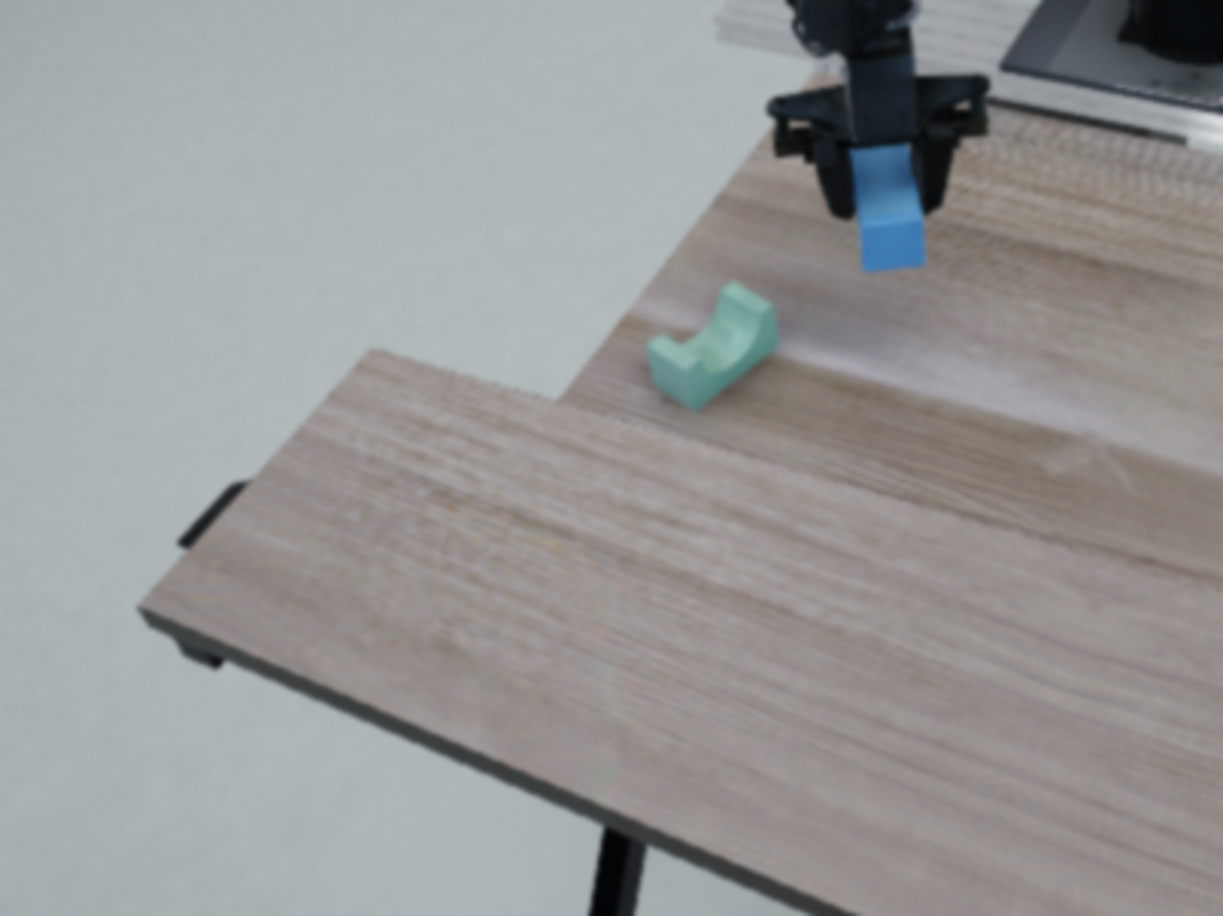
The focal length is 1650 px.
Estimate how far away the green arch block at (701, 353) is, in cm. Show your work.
Actual span ≈ 7.2 cm
Opposite edges: (656, 388), (770, 303)
Span in the image = √((770 − 656)² + (388 − 303)²) = 142 px
Distance from the camera = focal length × actual span / span in the image = 1650 × 7.2 / 142 = 83.7 cm
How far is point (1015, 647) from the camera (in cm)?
54.8
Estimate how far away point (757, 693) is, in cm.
54.6
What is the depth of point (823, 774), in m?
0.522
